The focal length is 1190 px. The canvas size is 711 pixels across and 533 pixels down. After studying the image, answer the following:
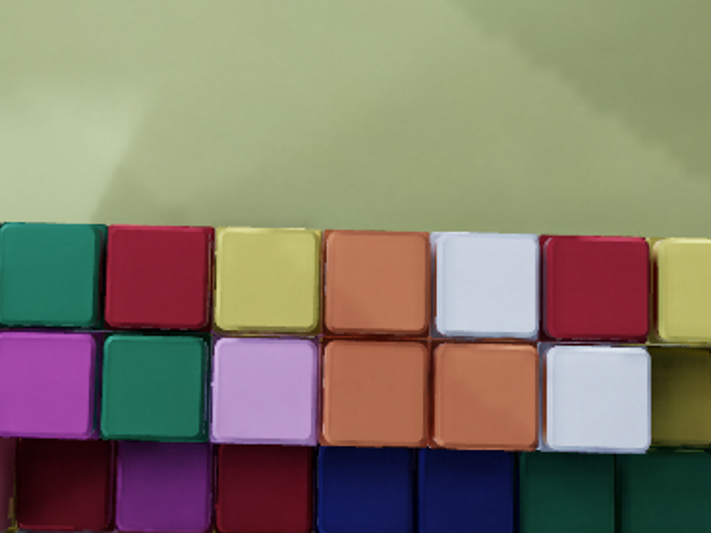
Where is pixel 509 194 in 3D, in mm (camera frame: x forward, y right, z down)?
(156, 20, -9)

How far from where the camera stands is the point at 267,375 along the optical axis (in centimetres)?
8.5

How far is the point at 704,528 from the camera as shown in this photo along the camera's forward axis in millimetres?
96

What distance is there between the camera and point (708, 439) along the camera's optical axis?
3.80 inches

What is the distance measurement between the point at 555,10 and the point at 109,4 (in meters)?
0.059

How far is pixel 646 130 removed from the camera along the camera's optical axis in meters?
0.158

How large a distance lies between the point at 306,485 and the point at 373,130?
7.1 cm

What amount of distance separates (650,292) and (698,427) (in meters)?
0.015

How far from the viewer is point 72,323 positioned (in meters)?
0.085

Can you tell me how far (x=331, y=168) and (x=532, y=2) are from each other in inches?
1.36

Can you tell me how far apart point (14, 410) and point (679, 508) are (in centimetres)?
5.2

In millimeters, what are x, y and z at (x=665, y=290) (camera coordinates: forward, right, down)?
(87, 22, 2)

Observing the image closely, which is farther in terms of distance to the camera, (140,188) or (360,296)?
(140,188)

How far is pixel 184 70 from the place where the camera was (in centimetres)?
15.5

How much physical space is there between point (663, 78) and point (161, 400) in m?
0.098

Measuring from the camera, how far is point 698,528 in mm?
96

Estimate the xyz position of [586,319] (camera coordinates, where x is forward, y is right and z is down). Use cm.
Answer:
(8.7, 1.7, 0.4)

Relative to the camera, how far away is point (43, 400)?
0.277ft

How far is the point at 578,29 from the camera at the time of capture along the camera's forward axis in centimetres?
15.8
